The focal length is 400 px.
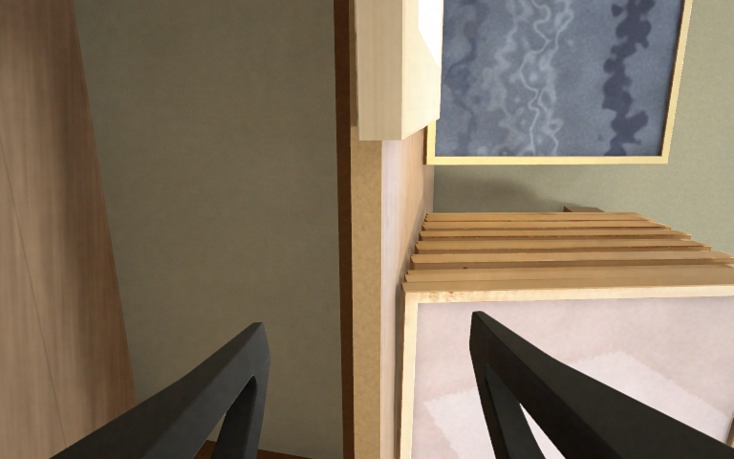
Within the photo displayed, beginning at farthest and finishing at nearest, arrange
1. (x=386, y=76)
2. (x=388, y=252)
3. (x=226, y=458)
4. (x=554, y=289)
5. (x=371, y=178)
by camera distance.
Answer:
(x=554, y=289) → (x=388, y=252) → (x=371, y=178) → (x=386, y=76) → (x=226, y=458)

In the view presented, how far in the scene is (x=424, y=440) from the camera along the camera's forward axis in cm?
33.7

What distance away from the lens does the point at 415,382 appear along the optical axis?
32.1cm

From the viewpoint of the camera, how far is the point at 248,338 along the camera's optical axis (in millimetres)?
99

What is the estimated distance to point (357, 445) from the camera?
0.890 ft

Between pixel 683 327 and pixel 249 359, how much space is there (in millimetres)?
365

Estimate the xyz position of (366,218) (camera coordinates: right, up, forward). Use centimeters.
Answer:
(0.0, 0.6, 23.4)

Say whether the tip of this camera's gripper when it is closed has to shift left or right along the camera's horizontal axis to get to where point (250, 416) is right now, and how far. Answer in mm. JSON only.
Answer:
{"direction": "left", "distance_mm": 29}

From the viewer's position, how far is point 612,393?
2.60 inches

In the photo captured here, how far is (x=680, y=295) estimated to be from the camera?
1.010 ft

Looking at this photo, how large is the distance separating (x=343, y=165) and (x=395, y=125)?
0.293m

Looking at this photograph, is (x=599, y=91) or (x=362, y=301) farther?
(x=599, y=91)

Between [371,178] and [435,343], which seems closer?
[371,178]

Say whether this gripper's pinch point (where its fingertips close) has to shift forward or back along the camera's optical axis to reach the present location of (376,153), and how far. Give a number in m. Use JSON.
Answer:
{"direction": "forward", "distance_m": 0.108}

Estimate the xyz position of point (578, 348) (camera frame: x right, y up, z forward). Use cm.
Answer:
(17.0, -9.6, 32.1)

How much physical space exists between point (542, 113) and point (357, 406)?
0.396m

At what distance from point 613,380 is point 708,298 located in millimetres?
98

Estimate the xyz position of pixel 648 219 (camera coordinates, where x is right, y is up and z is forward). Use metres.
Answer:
(0.374, 0.013, 0.531)

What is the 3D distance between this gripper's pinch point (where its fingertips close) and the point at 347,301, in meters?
0.373

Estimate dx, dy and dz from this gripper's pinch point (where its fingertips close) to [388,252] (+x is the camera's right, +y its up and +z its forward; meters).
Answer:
(0.014, 0.015, 0.145)

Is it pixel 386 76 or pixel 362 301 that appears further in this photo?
pixel 362 301

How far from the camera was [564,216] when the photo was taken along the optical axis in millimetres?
549

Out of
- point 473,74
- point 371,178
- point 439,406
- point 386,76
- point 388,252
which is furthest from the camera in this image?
point 473,74

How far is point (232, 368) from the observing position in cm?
8.8

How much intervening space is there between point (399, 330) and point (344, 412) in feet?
0.815

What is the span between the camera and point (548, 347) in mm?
319

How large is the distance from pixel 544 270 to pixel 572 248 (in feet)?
0.235
